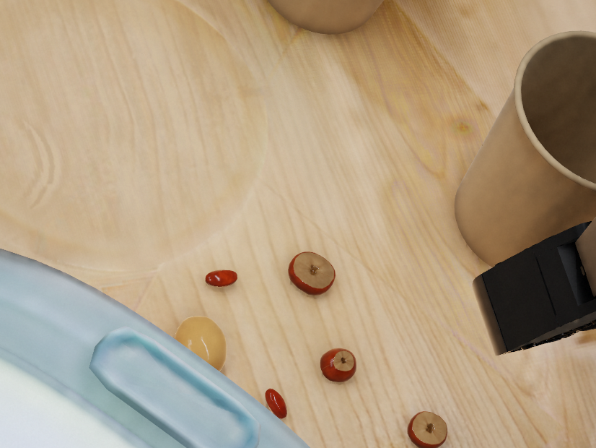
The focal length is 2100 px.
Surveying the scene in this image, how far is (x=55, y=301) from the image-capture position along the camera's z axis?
470mm

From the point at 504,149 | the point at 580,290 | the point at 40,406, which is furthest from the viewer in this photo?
the point at 504,149

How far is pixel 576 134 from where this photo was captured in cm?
83.6

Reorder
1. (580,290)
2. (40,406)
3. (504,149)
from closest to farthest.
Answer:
1. (40,406)
2. (580,290)
3. (504,149)

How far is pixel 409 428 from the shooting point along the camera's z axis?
776 millimetres

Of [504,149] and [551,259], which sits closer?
[551,259]

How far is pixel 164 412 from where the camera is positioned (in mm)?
459

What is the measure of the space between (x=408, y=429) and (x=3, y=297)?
33.6 centimetres

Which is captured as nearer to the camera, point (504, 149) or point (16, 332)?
point (16, 332)

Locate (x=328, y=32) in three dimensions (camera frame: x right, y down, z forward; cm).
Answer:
(1.3, -7.8, 85.8)

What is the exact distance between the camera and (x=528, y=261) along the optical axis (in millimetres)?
652

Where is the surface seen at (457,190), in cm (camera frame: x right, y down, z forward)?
(6.4, -1.3, 84.1)

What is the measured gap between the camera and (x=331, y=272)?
0.798m

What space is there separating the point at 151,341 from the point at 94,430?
0.030m

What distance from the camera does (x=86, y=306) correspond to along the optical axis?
0.474 metres

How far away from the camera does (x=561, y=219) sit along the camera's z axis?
784 mm

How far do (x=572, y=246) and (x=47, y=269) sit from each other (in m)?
0.215

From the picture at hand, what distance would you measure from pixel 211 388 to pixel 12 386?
0.154 feet

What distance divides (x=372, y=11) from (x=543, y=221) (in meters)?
0.126

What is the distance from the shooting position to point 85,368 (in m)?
0.460

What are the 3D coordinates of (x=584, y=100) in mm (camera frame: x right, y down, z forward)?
(112, -48, 821)

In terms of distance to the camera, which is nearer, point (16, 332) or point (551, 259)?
point (16, 332)

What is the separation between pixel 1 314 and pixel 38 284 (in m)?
0.015
